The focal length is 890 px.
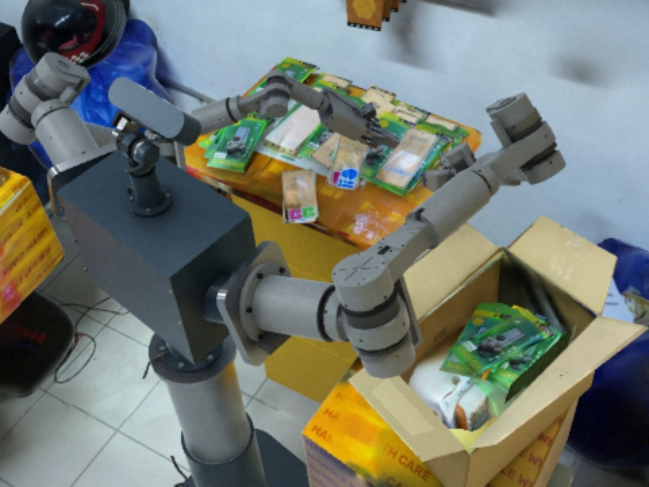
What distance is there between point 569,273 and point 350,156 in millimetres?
596

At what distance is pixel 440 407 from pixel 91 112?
175.8cm

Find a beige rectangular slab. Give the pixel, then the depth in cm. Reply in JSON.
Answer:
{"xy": [410, 150], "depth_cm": 206.1}

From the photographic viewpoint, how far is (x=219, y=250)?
1.30 m

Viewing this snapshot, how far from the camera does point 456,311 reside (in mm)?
1827

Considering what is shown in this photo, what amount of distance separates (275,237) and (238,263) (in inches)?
37.89

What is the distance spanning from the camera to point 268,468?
2412 mm

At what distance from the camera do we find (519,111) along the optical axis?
1290 millimetres

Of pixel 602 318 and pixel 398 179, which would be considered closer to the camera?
pixel 602 318

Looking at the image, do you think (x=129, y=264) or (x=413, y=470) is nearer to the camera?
(x=129, y=264)

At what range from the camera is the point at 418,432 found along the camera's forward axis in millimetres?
1547

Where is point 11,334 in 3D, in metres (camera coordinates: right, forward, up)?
(-1.019, 2.864, -0.297)

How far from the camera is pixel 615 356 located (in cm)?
238.5

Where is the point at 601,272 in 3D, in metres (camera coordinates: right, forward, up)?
(0.530, 1.730, -0.056)

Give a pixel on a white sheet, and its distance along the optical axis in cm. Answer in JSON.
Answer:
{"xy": [291, 125], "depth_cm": 218.5}

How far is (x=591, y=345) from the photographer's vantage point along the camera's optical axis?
1.62 m

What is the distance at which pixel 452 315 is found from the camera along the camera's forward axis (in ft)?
5.98

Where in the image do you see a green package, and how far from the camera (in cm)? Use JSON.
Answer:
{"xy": [526, 333], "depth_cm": 176.8}

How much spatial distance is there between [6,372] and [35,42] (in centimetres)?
110.1

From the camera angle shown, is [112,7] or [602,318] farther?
[112,7]
